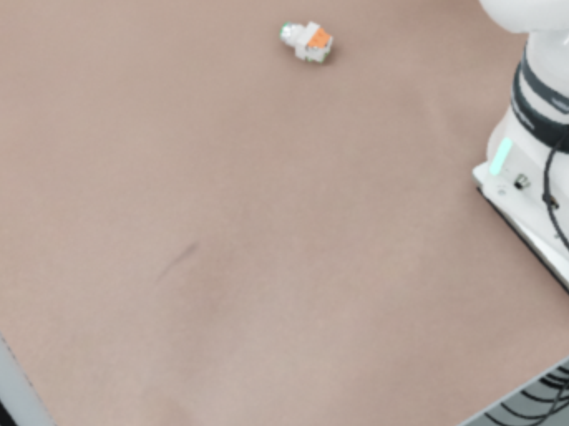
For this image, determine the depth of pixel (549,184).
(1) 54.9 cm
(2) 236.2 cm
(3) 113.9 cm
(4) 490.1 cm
3
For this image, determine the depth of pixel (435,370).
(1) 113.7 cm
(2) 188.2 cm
1
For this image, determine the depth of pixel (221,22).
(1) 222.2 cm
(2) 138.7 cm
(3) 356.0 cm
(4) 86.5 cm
2
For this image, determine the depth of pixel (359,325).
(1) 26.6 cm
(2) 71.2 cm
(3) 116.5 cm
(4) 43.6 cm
3
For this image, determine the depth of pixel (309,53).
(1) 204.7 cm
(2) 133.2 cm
2
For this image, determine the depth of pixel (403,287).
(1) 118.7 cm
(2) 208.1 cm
1
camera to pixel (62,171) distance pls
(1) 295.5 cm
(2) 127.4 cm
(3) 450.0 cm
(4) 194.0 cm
2
